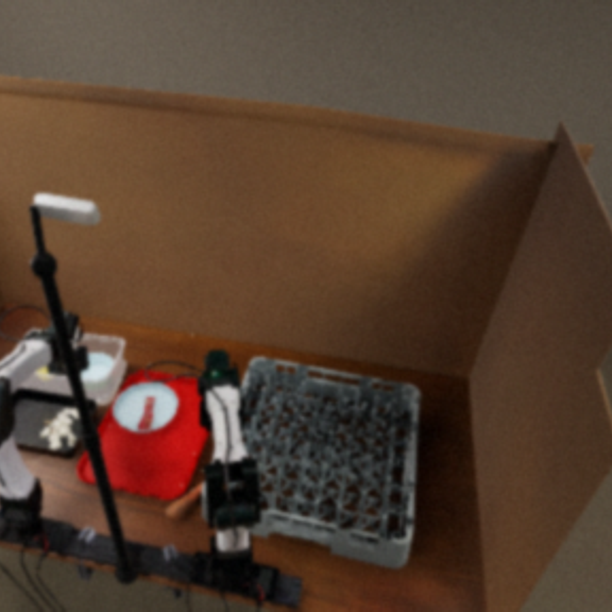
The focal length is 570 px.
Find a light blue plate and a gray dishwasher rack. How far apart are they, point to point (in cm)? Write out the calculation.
Light blue plate: pixel (166, 398), depth ≈ 170.5 cm
Gray dishwasher rack: pixel (270, 523), depth ≈ 134.3 cm
Offset in the image plane ≈ 38.5 cm
Depth offset = 170.5 - 134.3 = 36.2 cm
Distance = √(offset in the image plane² + depth offset²) = √(38.5² + 36.2²) = 52.8 cm
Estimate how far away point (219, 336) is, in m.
1.924
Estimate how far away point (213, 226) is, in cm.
165.5
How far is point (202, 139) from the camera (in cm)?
149.4
